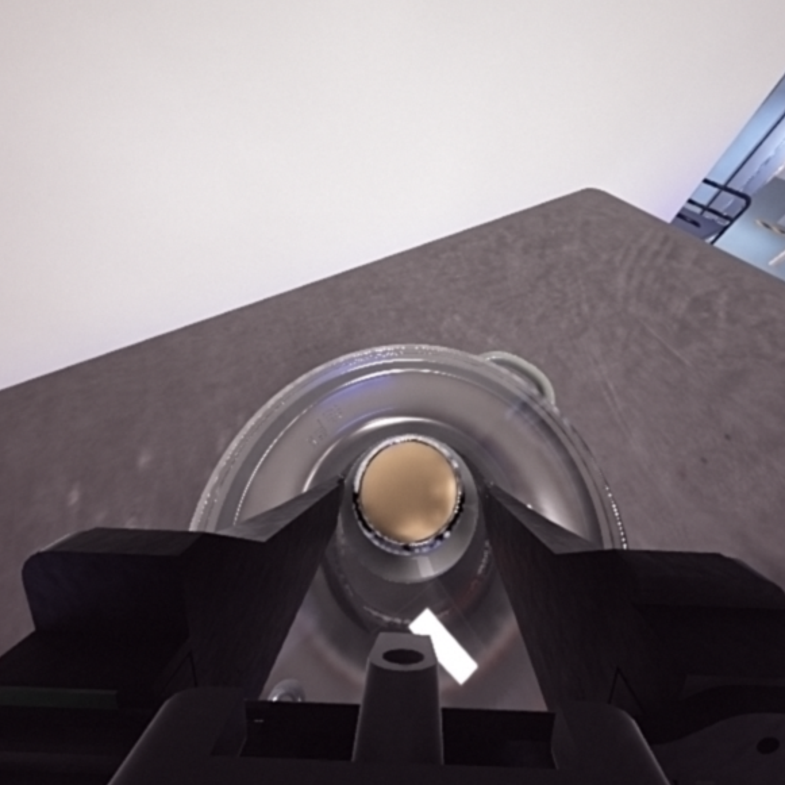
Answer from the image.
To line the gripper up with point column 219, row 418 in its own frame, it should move 238 millimetres to the left and 28 millimetres down.
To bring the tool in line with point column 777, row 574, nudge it right.
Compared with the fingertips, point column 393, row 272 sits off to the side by 43 millimetres to the left.
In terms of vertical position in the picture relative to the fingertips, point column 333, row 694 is further down.
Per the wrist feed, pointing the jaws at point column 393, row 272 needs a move up.
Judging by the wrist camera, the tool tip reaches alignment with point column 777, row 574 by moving down.
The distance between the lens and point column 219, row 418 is 329 millimetres.
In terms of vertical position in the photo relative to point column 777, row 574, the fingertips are further up.
